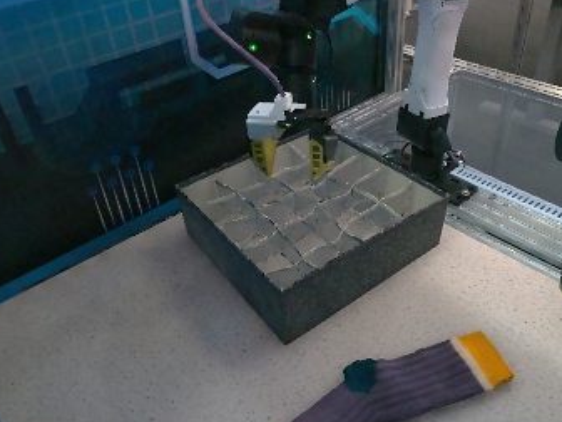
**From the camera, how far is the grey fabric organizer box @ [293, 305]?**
0.671 meters.

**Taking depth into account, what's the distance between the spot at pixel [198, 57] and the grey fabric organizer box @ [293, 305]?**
0.496 meters.

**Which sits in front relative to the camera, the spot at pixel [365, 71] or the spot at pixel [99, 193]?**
The spot at pixel [99, 193].

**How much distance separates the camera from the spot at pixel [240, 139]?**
1.063 meters.

